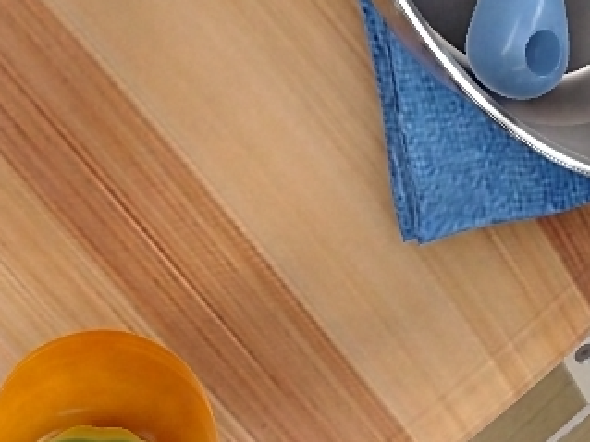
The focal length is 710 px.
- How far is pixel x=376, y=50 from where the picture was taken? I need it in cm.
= 16.0
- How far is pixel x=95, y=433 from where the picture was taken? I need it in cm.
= 8.1
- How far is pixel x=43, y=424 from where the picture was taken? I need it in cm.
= 8.9
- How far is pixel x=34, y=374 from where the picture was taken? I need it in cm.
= 9.6
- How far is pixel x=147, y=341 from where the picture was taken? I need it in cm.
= 11.0
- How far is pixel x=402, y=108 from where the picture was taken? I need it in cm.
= 15.9
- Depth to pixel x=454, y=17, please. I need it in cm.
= 15.8
